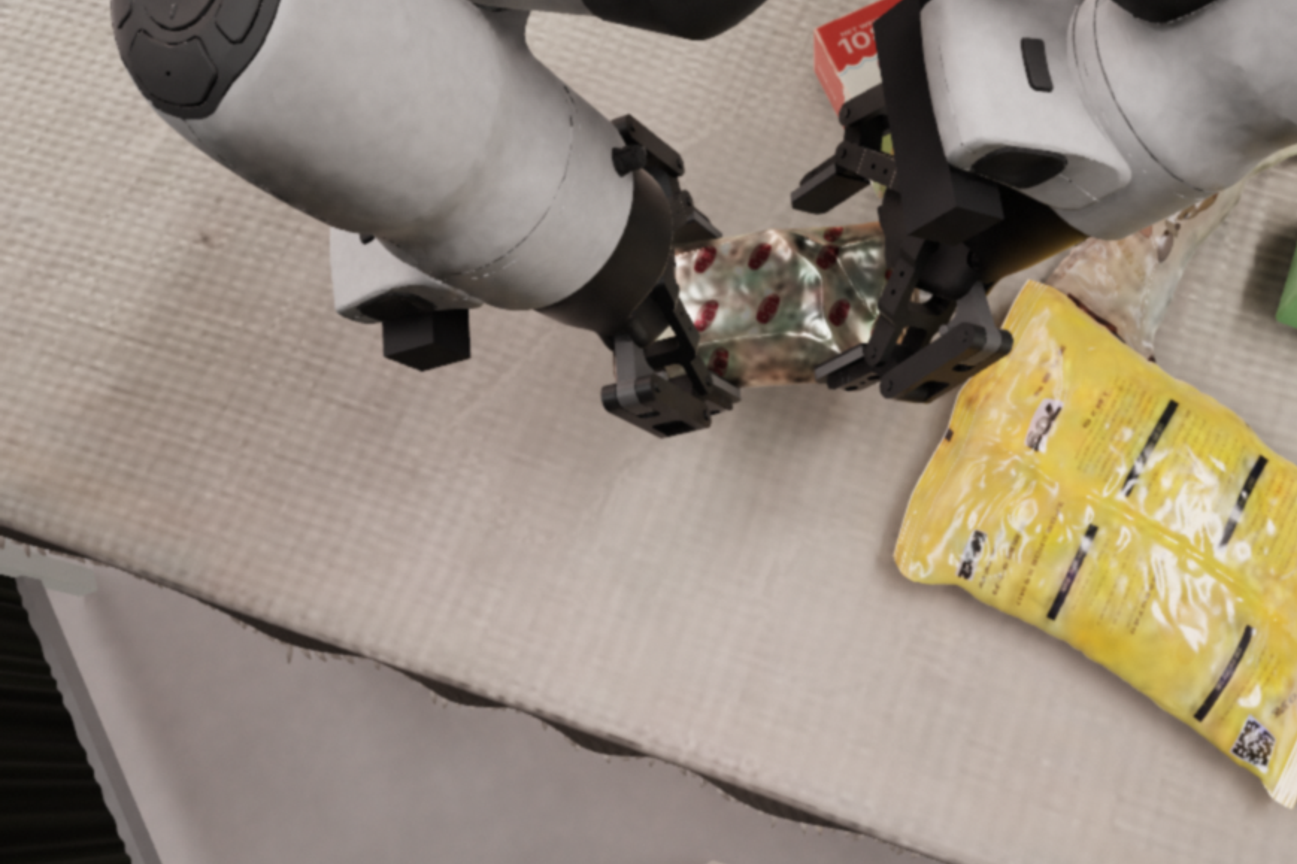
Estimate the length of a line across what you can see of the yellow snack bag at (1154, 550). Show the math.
Physical span ~ 15.4 cm
Opposite edges: (1090, 659), (1235, 413)
Span in pixels = sqrt((1235 - 1090)**2 + (659 - 413)**2) = 286 px
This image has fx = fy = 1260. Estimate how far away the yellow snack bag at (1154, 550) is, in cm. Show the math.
Depth = focal length * physical span / span in pixels = 1260 * 15.4 / 286 = 67.8 cm
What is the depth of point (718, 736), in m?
0.679
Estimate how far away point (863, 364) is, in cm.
57.7
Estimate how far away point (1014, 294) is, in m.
0.743
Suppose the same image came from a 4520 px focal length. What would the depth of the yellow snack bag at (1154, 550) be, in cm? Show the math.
Depth = focal length * physical span / span in pixels = 4520 * 15.4 / 286 = 243.4 cm
